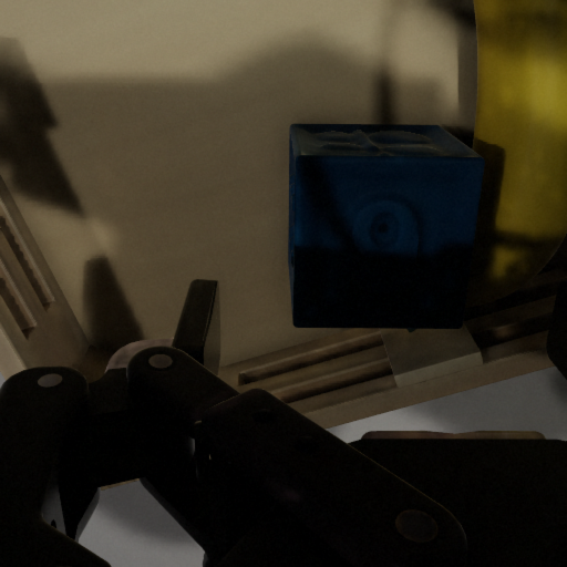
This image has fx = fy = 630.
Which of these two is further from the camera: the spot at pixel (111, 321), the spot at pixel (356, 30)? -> the spot at pixel (111, 321)
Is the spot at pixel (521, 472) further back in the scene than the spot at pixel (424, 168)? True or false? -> false
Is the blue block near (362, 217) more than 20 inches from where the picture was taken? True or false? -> false
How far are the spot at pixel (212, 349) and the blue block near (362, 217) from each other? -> approximately 2.7 inches
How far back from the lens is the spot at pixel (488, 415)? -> approximately 11.2 inches
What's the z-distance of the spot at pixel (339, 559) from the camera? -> approximately 3.1 inches
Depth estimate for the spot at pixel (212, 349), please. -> approximately 5.5 inches
